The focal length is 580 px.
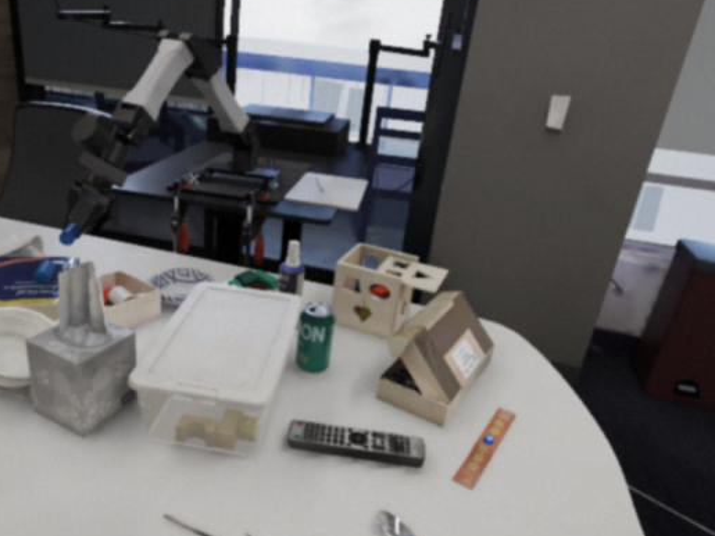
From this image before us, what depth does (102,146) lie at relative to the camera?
1.099 meters

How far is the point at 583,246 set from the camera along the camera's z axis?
2.346 metres

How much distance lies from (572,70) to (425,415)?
63.47 inches

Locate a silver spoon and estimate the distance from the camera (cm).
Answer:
(392, 528), 75.4 cm

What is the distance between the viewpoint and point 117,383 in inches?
33.92

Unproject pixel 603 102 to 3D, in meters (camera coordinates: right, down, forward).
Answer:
(0.861, -0.587, 2.146)

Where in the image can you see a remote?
[369, 440]

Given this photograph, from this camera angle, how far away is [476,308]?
8.249 ft

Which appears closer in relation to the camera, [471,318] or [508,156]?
[471,318]

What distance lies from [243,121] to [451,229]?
1157 millimetres

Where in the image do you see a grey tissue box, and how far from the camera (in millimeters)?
(95, 388), 818 millimeters

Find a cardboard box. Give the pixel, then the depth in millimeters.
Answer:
(435,370), 970 millimeters

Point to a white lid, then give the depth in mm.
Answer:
(243,371), 837 mm

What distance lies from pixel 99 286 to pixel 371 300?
22.16 inches

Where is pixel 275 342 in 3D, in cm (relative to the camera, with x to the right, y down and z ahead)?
(-13.1, 11.7, 91.5)

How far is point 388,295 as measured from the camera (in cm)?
126.9

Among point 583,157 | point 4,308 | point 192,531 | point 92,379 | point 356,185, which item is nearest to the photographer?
point 192,531

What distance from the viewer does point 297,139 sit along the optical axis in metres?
2.051

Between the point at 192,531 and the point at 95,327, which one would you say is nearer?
the point at 192,531

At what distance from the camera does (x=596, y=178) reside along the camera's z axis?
88.39 inches

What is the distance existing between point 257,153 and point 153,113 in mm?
814

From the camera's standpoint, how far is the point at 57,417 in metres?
0.835
